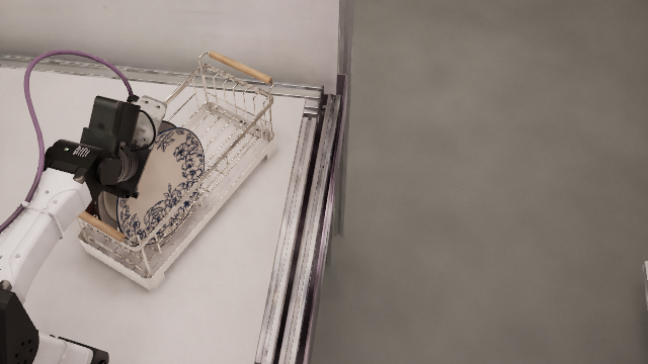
The depth at the spot at pixel <465, 160> is 2.62 meters.
Along the camera's viewing axis, the wire dish rack at <246, 69> is 1.54 meters out.
The z-distance from the camera to the spot at pixel <587, 320> is 2.27 meters.
